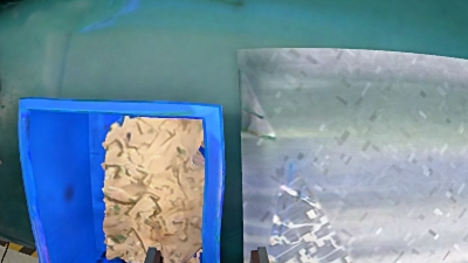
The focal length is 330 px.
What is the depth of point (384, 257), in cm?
21.2
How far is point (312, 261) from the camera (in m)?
0.22
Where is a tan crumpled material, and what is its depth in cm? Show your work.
Location: (157, 194)
Opposite edges: (134, 193), (173, 202)
Size in the image = √((173 − 134)² + (202 − 193)²) = 40 px
Actual size ≈ 2.6 cm
Depth = focal length × actual size / size in the image = 330 × 2.6 / 40 = 21.4 cm
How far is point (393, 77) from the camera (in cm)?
18.1
